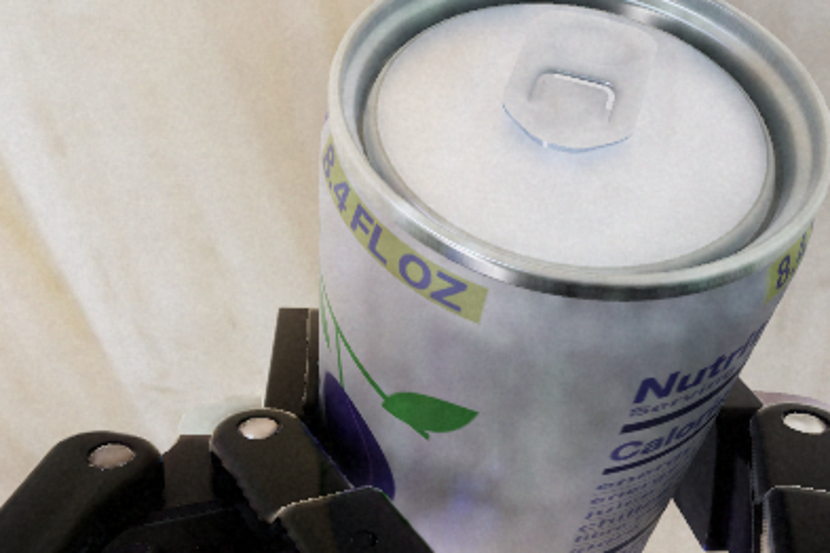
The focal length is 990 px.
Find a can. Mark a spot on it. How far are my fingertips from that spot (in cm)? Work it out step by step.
Where the fingertips would meet: pixel (471, 349), depth ≈ 17.1 cm
Can: pixel (567, 184), depth ≈ 9.8 cm
Ahead = object depth - fingertip depth = 9.8 - 17.1 = -7.3 cm
Right of the fingertips ≈ -0.3 cm
Down from the fingertips ≈ -3.0 cm
Total distance = √(ahead² + right² + down²) = √((-7.3)² + (-0.3)² + (-3.0)²) = 7.9 cm
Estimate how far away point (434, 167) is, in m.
0.101
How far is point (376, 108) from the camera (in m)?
0.108
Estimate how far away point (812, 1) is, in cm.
16.9
